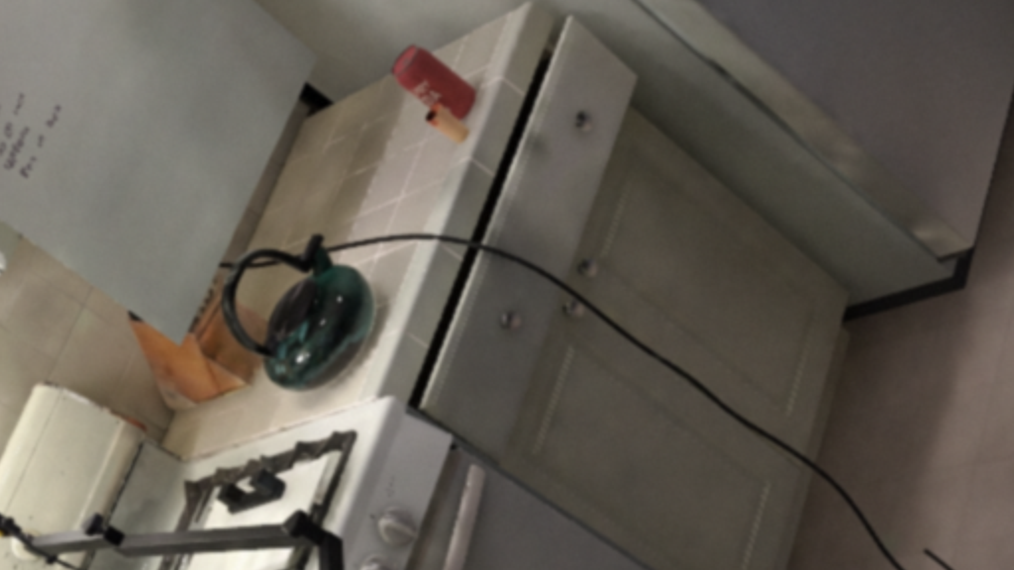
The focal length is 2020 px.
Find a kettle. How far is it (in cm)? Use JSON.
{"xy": [331, 321], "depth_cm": 288.2}
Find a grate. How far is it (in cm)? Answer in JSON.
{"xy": [191, 491], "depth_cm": 311.5}
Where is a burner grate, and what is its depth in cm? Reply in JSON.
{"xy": [305, 452], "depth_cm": 288.0}
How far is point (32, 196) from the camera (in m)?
2.860
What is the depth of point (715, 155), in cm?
334.7
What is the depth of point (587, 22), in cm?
316.0
